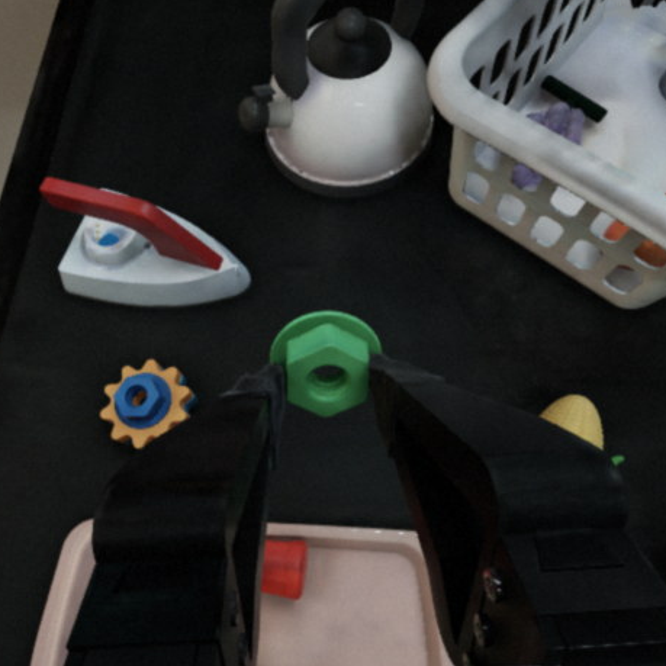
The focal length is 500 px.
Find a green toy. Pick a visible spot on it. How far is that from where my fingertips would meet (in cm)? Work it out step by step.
Where the fingertips would meet: pixel (323, 365), depth ~ 15.0 cm
Green toy: pixel (333, 341), depth ~ 13.8 cm
Forward = object depth - fingertip depth = 13.8 - 15.0 = -1.2 cm
Right of the fingertips ~ 0.2 cm
Down from the fingertips ~ -0.7 cm
Straight-line distance = sqrt(forward**2 + right**2 + down**2) = sqrt((-1.2)**2 + 0.2**2 + (-0.7)**2) = 1.4 cm
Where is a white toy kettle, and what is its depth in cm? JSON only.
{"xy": [360, 141], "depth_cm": 32.2}
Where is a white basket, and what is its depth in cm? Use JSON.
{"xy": [607, 177], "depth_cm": 22.3}
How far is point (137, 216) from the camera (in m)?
0.283
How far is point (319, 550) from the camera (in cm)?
28.2
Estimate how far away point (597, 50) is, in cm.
38.5
